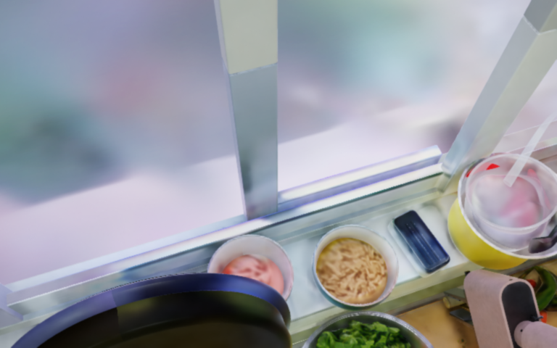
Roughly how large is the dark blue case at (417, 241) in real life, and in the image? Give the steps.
Real size ≈ 10.7 cm
Edges: (399, 215), (438, 271)
Apparent size = √((438 - 399)² + (271 - 215)²) = 68 px
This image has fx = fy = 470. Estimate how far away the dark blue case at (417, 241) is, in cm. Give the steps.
Distance = focal length × real size / apparent size = 470 × 10.7 / 68 = 74.0 cm
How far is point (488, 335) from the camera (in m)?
0.694
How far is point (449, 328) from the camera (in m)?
0.840
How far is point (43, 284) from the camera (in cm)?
69.2
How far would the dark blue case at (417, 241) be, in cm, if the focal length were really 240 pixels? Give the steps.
Distance = focal length × real size / apparent size = 240 × 10.7 / 68 = 37.8 cm
